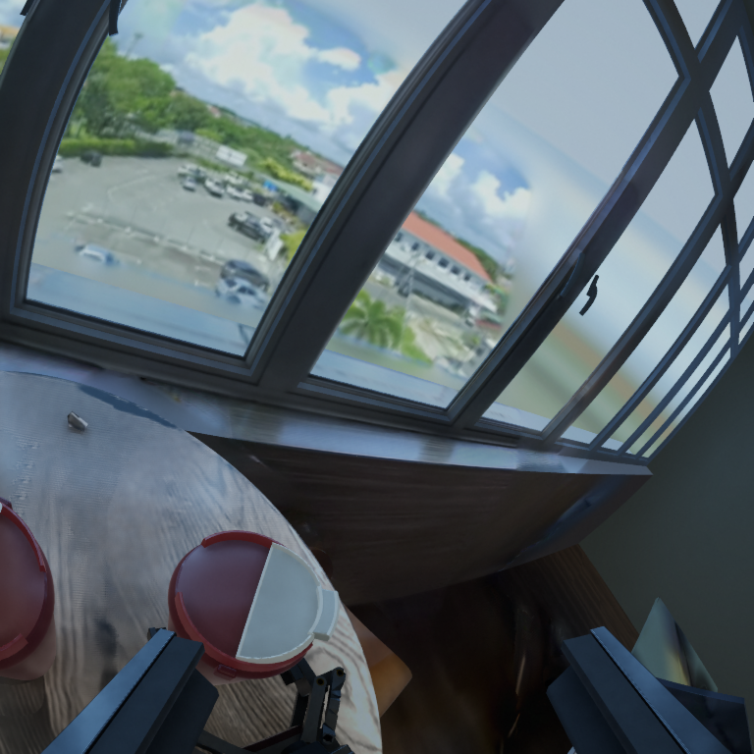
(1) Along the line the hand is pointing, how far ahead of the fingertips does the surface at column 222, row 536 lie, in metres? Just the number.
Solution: 0.111
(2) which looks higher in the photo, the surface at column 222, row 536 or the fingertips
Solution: the surface at column 222, row 536
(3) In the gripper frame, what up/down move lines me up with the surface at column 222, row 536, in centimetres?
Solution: 2.6 down
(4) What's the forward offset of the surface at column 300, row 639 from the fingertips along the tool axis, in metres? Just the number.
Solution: 0.076
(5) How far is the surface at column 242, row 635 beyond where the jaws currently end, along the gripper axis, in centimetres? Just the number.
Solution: 6.8
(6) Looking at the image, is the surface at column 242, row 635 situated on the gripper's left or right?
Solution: left
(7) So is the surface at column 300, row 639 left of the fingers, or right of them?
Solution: left
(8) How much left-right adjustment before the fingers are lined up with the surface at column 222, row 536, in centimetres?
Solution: 9.0 left
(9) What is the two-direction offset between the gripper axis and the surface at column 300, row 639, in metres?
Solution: 0.040 left / 0.066 down
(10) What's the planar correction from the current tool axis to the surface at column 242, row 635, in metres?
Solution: 0.068 left / 0.062 down
